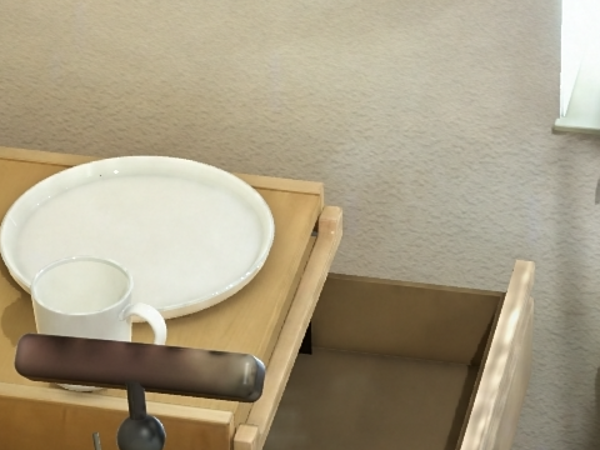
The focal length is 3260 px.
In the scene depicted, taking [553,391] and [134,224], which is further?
[553,391]

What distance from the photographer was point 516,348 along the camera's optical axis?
318.4 cm

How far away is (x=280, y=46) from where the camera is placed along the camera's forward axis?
10.748ft

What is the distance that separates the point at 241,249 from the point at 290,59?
245 mm

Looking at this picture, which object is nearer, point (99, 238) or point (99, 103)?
point (99, 238)

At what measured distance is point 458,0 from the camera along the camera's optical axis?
319.9 centimetres

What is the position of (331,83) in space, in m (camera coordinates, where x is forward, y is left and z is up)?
(3.287, -0.032, 0.143)

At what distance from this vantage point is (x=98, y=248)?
3.140 m

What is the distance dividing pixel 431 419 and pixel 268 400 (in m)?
0.255

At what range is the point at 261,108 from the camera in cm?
332.3

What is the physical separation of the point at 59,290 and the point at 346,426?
0.372m

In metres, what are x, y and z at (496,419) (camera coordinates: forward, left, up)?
(3.092, -0.187, -0.185)

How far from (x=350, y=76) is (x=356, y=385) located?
0.310 m

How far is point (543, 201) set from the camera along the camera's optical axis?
330.9 cm

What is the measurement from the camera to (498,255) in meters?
3.359

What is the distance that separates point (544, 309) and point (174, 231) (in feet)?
1.458

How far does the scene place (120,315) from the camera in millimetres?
2917

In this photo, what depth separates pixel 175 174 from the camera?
324.1 cm

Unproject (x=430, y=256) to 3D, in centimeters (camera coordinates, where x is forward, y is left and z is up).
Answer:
(337.9, -13.6, -3.3)

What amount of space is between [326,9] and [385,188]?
0.214m

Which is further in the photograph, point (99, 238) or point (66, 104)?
point (66, 104)
